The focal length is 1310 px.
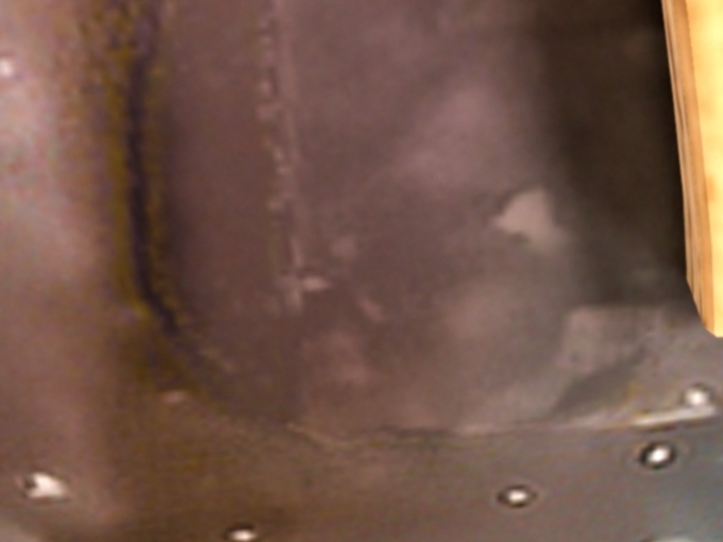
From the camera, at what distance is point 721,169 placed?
0.580ft

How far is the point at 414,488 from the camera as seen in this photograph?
236 millimetres

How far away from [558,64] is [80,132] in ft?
0.225

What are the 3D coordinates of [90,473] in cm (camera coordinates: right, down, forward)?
(-4.8, 3.6, 22.9)

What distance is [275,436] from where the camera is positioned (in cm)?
22.6

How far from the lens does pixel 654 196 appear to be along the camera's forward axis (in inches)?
7.85

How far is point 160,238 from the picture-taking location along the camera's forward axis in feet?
0.652

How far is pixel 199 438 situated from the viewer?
0.740 ft

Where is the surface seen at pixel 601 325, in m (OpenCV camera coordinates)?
(0.039, 0.009, 0.215)

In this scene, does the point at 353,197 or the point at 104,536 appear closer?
the point at 353,197

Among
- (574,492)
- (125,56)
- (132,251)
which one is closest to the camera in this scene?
(125,56)

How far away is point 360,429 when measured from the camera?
0.226 m

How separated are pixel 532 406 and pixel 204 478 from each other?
59mm

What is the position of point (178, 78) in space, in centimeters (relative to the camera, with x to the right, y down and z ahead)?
(-2.6, -2.7, 18.2)

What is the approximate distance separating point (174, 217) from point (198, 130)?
1.6cm

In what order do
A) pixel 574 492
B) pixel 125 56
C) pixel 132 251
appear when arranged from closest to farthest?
1. pixel 125 56
2. pixel 132 251
3. pixel 574 492

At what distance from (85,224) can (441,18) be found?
2.44 inches

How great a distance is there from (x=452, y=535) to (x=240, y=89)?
4.02 inches

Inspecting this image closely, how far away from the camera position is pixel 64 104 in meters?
0.184

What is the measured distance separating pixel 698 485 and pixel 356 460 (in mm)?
62

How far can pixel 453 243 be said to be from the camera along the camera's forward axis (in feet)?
0.665

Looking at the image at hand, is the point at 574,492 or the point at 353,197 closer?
the point at 353,197

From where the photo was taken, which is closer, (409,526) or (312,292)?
(312,292)
